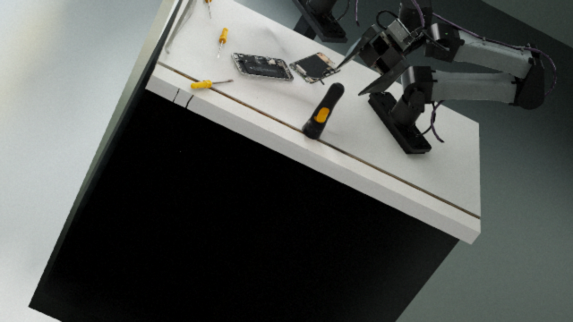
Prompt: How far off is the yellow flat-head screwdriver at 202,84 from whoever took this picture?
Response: 2.62 m

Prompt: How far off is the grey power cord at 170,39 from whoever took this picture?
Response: 2.55 m

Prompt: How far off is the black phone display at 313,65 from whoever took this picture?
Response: 2.92 m

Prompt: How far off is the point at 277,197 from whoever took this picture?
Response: 2.81 m

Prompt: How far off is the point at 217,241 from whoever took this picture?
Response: 2.91 m

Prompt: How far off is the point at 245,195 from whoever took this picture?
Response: 2.82 m

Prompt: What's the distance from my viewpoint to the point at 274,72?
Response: 2.80 m

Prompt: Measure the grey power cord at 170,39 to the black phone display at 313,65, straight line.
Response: 0.48 m

